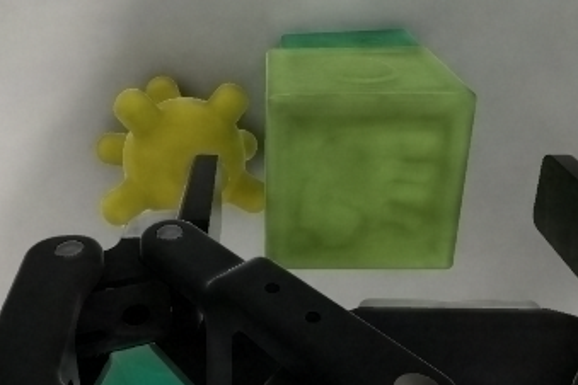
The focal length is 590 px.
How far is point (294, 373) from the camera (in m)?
0.082
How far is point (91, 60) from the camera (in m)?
0.262
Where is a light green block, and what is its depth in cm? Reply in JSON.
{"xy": [394, 154], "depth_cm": 15.7}
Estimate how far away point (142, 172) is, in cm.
22.4
